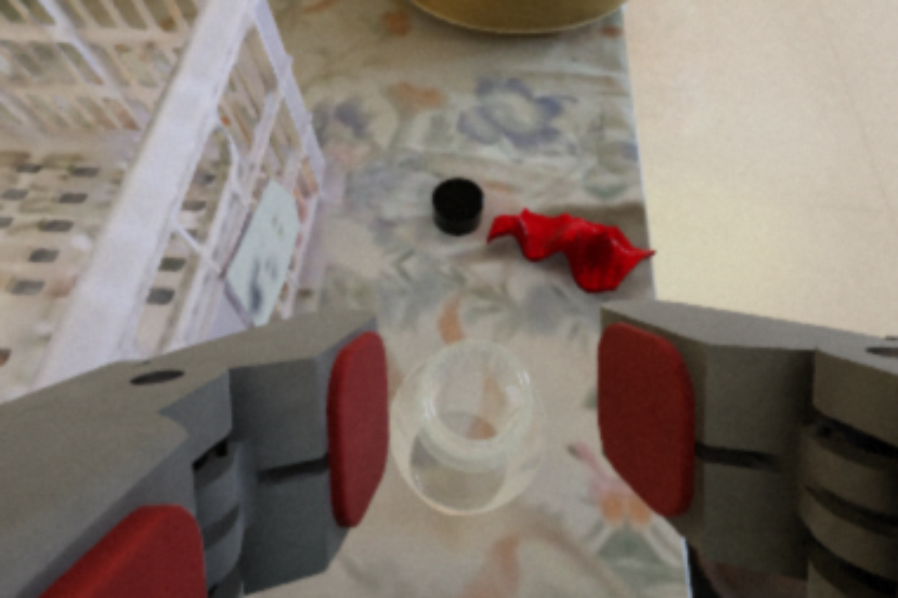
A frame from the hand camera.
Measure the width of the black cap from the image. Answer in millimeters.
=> 34 mm
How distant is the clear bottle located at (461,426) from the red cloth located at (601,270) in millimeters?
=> 129 mm
